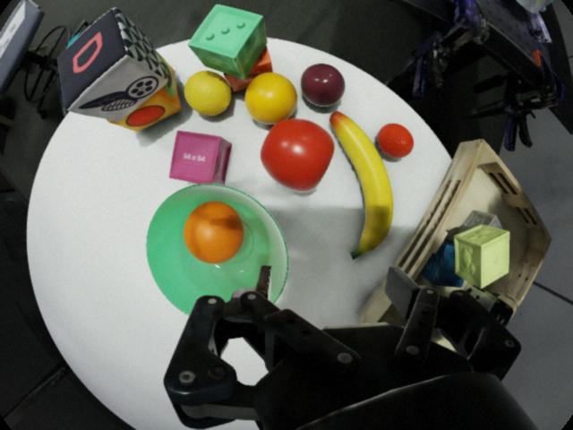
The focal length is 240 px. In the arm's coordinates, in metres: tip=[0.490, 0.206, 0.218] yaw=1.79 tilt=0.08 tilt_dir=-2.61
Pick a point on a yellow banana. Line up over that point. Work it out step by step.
Yellow banana: at (379, 188)
Where the gripper would land: (311, 231)
Error right in the picture ≈ 0.073 m
Error up in the picture ≈ 0.060 m
Picture right, in the arm's axes = (cos(yaw), sin(yaw)) = (cos(1.79), sin(1.79)) = (-0.217, 0.976)
Picture up, in the arm's axes = (-sin(yaw), cos(yaw)) = (-0.976, -0.217)
Move = error right × picture right + error up × picture up = 0.073 × (-0.217, 0.976) + 0.060 × (-0.976, -0.217) = (-0.074, 0.058) m
Target = tip + move = (0.490, 0.206) + (-0.074, 0.058) = (0.416, 0.264) m
Distance to move = √((-0.074)² + 0.058²) = 0.094 m
Lined up already (within 0.02 m)? 0.094 ≥ 0.02, so no
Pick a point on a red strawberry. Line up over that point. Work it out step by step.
Red strawberry: at (397, 133)
Where the gripper would land: (311, 231)
Error right in the picture ≈ 0.090 m
Error up in the picture ≈ 0.124 m
Picture right, in the arm's axes = (cos(yaw), sin(yaw)) = (cos(1.79), sin(1.79)) = (-0.217, 0.976)
Picture up, in the arm's axes = (-sin(yaw), cos(yaw)) = (-0.976, -0.217)
Move = error right × picture right + error up × picture up = 0.090 × (-0.217, 0.976) + 0.124 × (-0.976, -0.217) = (-0.141, 0.061) m
Target = tip + move = (0.490, 0.206) + (-0.141, 0.061) = (0.349, 0.267) m
Distance to move = √((-0.141)² + 0.061²) = 0.154 m
Lined up already (within 0.02 m)? 0.154 ≥ 0.02, so no
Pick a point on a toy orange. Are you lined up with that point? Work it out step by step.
Toy orange: at (223, 236)
Where the gripper would land: (311, 231)
Error right in the picture ≈ -0.096 m
Error up in the picture ≈ 0.006 m, ignoring height (the point only appears below the landing spot because of the viewpoint)
Picture right, in the arm's axes = (cos(yaw), sin(yaw)) = (cos(1.79), sin(1.79)) = (-0.217, 0.976)
Picture up, in the arm's axes = (-sin(yaw), cos(yaw)) = (-0.976, -0.217)
Move = error right × picture right + error up × picture up = -0.096 × (-0.217, 0.976) + 0.006 × (-0.976, -0.217) = (0.015, -0.095) m
Target = tip + move = (0.490, 0.206) + (0.015, -0.095) = (0.505, 0.111) m
Distance to move = √(0.015² + (-0.095)²) = 0.096 m
Lined up (within 0.02 m)? 0.096 ≥ 0.02, so no
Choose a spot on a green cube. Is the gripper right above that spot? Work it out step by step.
Green cube: at (218, 34)
Where the gripper would land: (311, 231)
Error right in the picture ≈ -0.101 m
Error up in the picture ≈ 0.202 m
Picture right, in the arm's axes = (cos(yaw), sin(yaw)) = (cos(1.79), sin(1.79)) = (-0.217, 0.976)
Picture up, in the arm's axes = (-sin(yaw), cos(yaw)) = (-0.976, -0.217)
Move = error right × picture right + error up × picture up = -0.101 × (-0.217, 0.976) + 0.202 × (-0.976, -0.217) = (-0.175, -0.142) m
Target = tip + move = (0.490, 0.206) + (-0.175, -0.142) = (0.315, 0.064) m
Distance to move = √((-0.175)² + (-0.142)²) = 0.225 m
Lined up (within 0.02 m)? 0.225 ≥ 0.02, so no
